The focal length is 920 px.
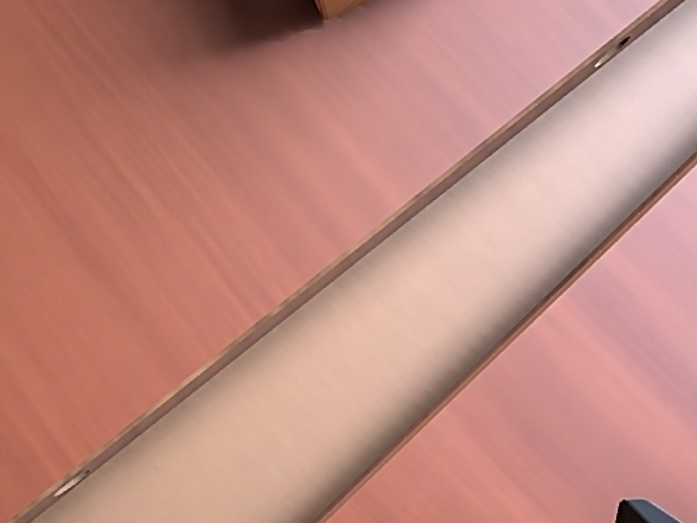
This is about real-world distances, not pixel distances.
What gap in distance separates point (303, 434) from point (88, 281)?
0.166ft

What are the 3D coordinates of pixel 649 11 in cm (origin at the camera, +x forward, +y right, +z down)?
(16.3, 5.1, -4.3)

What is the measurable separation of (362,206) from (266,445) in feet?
0.169

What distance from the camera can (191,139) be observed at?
166mm

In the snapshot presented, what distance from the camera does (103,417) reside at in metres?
0.162

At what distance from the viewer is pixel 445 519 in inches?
6.17

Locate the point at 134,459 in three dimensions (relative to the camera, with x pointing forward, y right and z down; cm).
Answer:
(18.0, -4.3, 3.9)

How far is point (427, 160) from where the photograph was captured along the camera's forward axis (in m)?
0.163

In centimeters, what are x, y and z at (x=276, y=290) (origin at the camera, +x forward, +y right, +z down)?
(16.3, -1.3, 0.5)

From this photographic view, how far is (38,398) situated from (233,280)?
0.137 feet

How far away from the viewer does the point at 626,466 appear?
0.155 meters

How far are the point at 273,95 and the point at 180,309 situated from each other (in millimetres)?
42

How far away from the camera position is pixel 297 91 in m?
0.166

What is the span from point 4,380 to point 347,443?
0.065 metres

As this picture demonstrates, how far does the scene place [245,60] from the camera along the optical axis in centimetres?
16.7

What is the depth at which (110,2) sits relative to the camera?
17.0cm

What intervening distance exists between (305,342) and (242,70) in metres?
0.053

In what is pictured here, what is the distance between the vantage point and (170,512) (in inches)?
7.01
